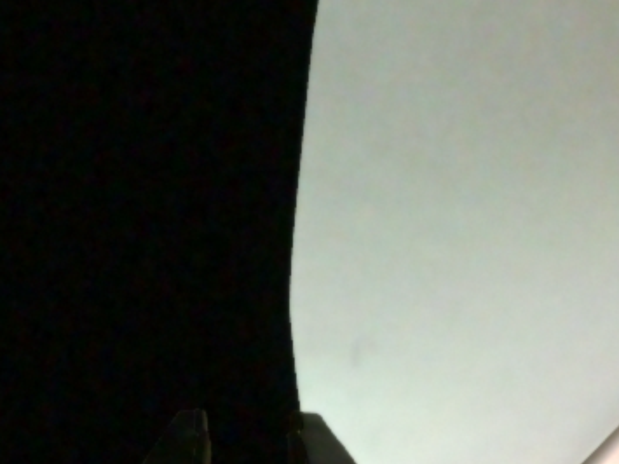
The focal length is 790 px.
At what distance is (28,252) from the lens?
0.131m

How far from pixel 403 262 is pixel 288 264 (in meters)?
0.317

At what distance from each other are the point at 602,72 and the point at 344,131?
0.109m

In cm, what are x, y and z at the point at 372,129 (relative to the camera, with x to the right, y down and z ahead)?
(2.8, -4.6, 36.0)

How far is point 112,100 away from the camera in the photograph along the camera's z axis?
5.91 inches

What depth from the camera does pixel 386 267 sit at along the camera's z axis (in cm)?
43.7

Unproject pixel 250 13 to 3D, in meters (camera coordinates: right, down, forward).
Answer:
(-0.012, -0.045, 0.161)

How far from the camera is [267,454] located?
0.102m

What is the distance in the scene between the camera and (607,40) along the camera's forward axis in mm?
322

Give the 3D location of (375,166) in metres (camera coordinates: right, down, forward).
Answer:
(0.031, -0.031, 0.378)

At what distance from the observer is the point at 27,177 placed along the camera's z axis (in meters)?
0.142

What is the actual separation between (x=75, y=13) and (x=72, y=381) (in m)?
0.089

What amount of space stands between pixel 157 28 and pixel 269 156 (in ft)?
0.148

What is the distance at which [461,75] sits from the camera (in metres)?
0.336

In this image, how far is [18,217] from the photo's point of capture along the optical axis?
13.6 cm

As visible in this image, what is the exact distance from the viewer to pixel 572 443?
59.0cm

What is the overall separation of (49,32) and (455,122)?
0.735 ft
